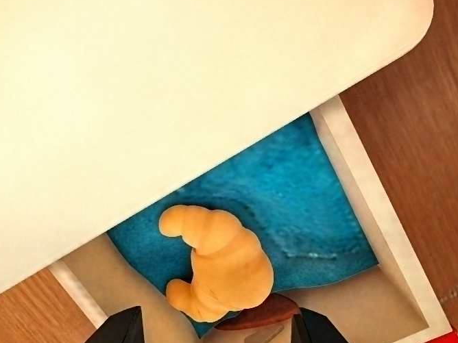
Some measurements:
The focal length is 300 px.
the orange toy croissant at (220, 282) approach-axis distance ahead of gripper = 30 millimeters.
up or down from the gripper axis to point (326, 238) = Up.
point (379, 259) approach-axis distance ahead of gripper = 38 millimeters.
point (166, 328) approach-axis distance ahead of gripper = 40 millimeters.
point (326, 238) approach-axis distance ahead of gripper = 45 millimeters.
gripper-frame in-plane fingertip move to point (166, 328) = Left by 25 millimeters, down by 31 millimeters.
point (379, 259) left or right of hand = Right.
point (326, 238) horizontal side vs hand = Right.
